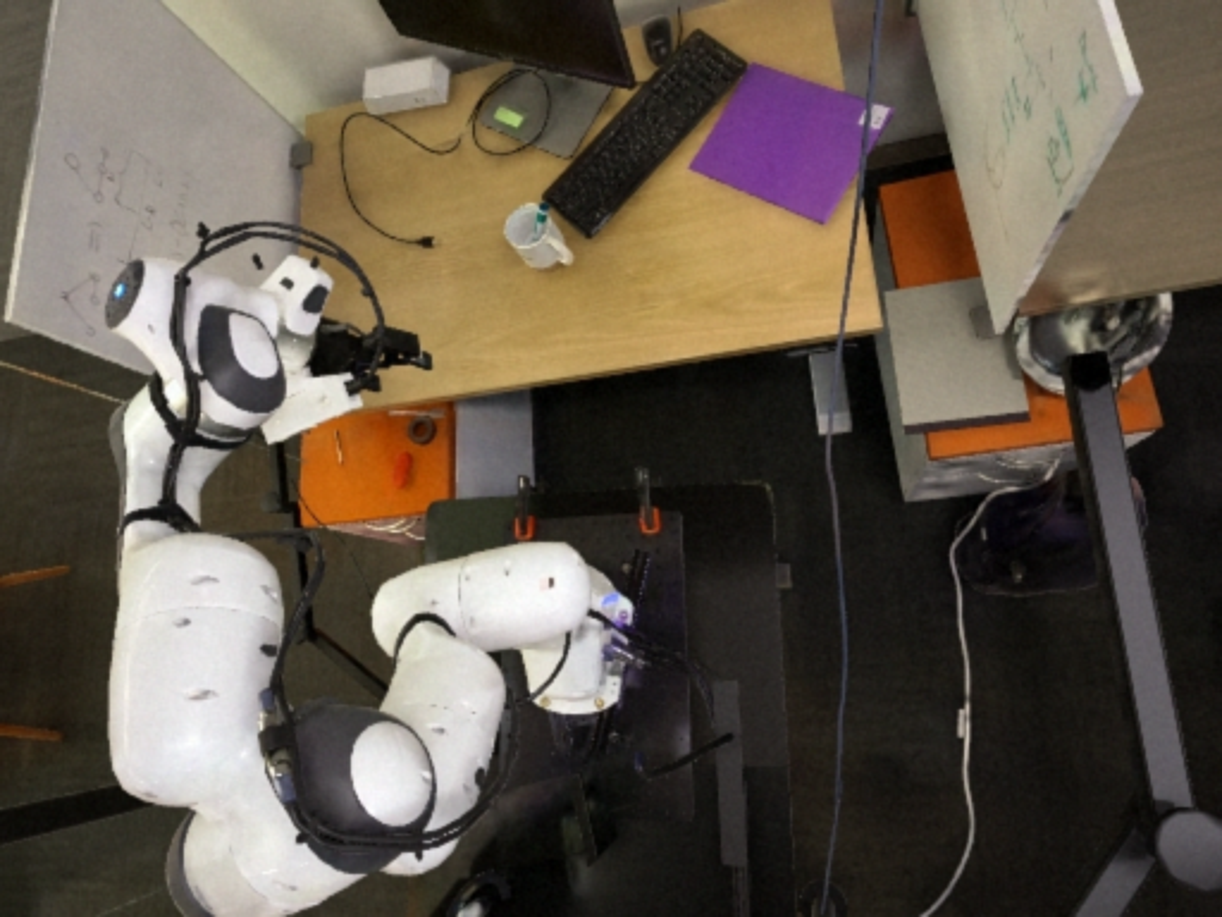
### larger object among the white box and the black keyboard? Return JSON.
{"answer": "black keyboard"}

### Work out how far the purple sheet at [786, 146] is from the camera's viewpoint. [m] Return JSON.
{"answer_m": 1.35}

